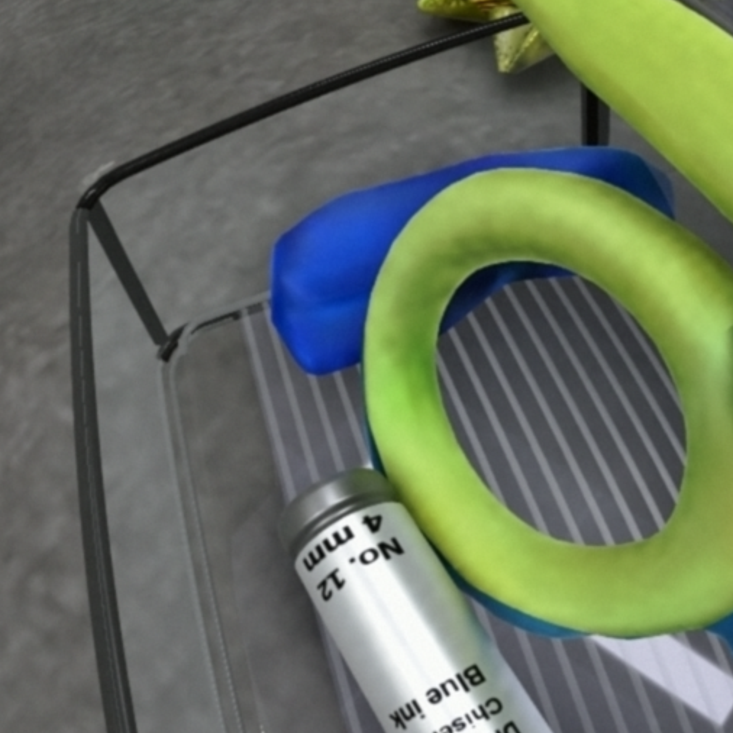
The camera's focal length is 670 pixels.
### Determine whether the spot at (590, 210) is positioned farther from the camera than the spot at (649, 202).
No

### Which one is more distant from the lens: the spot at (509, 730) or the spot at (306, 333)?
The spot at (306, 333)

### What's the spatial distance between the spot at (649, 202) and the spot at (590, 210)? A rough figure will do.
4 centimeters

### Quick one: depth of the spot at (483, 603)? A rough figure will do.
6 centimeters

